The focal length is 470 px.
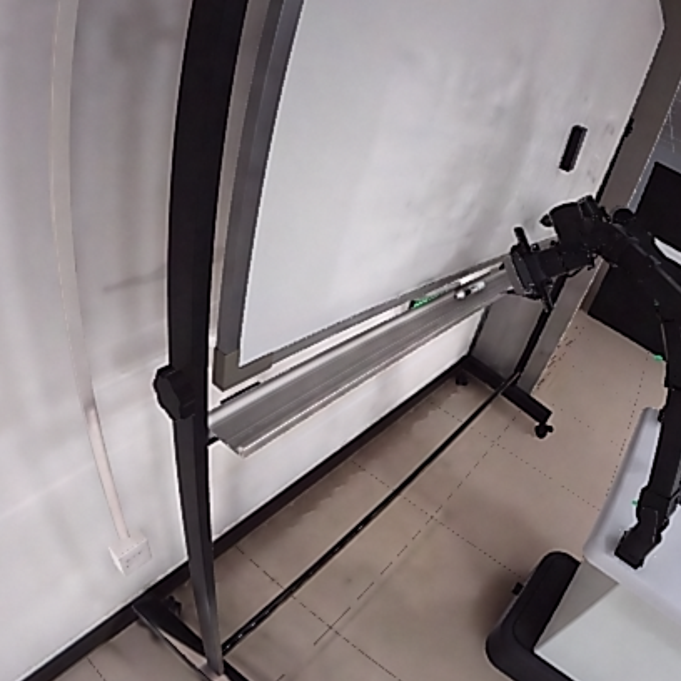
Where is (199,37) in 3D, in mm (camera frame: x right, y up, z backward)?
(-101, 221, -285)

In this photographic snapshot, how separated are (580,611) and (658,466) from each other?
0.57 meters

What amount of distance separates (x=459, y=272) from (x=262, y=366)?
518 mm

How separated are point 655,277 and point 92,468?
104.8 cm

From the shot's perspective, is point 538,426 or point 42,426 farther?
point 538,426

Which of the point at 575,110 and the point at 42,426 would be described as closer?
the point at 42,426

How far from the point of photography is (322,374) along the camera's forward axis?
61.4cm

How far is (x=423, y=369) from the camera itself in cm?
205.5

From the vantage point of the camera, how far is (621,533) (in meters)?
0.76

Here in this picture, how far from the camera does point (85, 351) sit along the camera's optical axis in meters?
0.68

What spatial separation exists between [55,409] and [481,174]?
2.648 feet

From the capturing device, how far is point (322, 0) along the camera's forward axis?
328 mm

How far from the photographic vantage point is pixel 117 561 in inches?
35.95

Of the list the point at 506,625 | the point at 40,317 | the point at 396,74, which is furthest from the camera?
the point at 506,625

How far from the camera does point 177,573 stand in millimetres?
1188

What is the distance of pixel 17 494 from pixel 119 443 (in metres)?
0.23

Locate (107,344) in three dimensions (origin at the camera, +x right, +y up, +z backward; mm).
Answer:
(-387, 4, -725)

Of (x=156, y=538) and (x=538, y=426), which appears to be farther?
(x=538, y=426)

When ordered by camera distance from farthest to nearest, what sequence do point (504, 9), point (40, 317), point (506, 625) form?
point (506, 625)
point (40, 317)
point (504, 9)

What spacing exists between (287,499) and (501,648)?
86.5 cm

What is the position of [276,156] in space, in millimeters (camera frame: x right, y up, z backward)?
(-57, 165, -398)

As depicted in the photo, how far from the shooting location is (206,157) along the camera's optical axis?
1.061 feet

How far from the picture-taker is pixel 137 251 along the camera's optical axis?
0.70m
